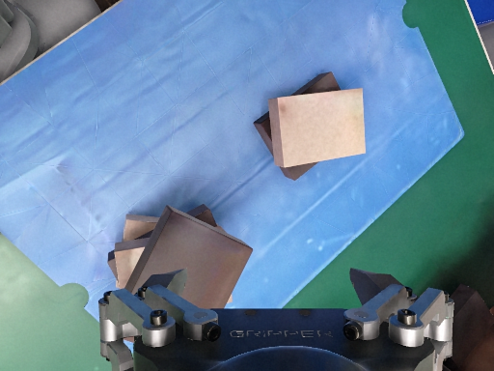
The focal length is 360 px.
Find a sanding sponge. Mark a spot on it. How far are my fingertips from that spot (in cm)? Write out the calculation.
Where the fingertips would meet: at (266, 265), depth ≈ 22.9 cm
Sanding sponge: at (325, 113), depth ≈ 35.9 cm
Forward = object depth - fingertip depth = 35.9 - 22.9 = 13.0 cm
Right of the fingertips ≈ 6.5 cm
Down from the fingertips ≈ -12.2 cm
Total distance = √(forward² + right² + down²) = √(13.0² + 6.5² + (-12.2)²) = 19.0 cm
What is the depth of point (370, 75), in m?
0.426
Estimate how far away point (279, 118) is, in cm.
34.4
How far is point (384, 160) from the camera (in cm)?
45.3
